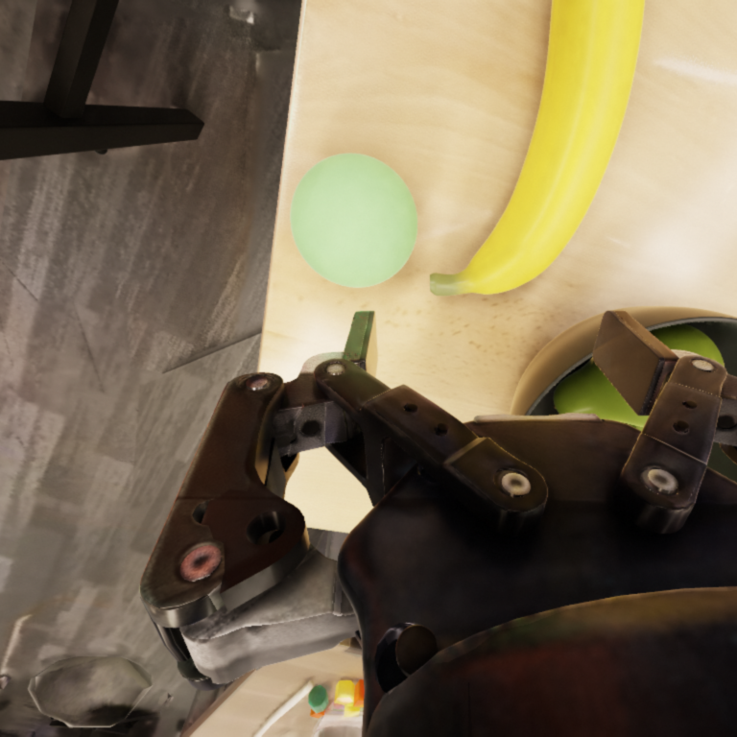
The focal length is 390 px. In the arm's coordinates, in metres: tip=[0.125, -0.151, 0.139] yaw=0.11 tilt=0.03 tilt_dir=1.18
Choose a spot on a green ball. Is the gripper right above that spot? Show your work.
Green ball: at (330, 231)
Going straight down, the gripper lands at: (454, 263)
Gap right in the picture ≈ -0.061 m
Gap up in the picture ≈ 0.030 m
Picture right, in the arm's axes = (cos(yaw), sin(yaw)) = (cos(0.11), sin(0.11)) = (0.994, 0.110)
Picture up, in the arm's axes = (-sin(yaw), cos(yaw)) = (-0.110, 0.994)
Move = gap right × picture right + gap up × picture up = -0.061 × (0.994, 0.110) + 0.030 × (-0.110, 0.994) = (-0.064, 0.023) m
Target = tip + move = (0.125, -0.151) + (-0.064, 0.023) = (0.061, -0.128) m
Length of the move = √((-0.064)² + 0.023²) = 0.068 m
Lined up (within 0.02 m)? 0.068 ≥ 0.02, so no
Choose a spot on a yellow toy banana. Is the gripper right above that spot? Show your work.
Yellow toy banana: at (549, 208)
Going straight down, the gripper lands at: (454, 263)
Gap right in the picture ≈ 0.037 m
Gap up in the picture ≈ 0.037 m
Picture right, in the arm's axes = (cos(yaw), sin(yaw)) = (cos(0.11), sin(0.11)) = (0.994, 0.110)
Picture up, in the arm's axes = (-sin(yaw), cos(yaw)) = (-0.110, 0.994)
Move = gap right × picture right + gap up × picture up = 0.037 × (0.994, 0.110) + 0.037 × (-0.110, 0.994) = (0.033, 0.041) m
Target = tip + move = (0.125, -0.151) + (0.033, 0.041) = (0.158, -0.110) m
Length of the move = √(0.033² + 0.041²) = 0.053 m
Lined up (within 0.02 m)? 0.053 ≥ 0.02, so no
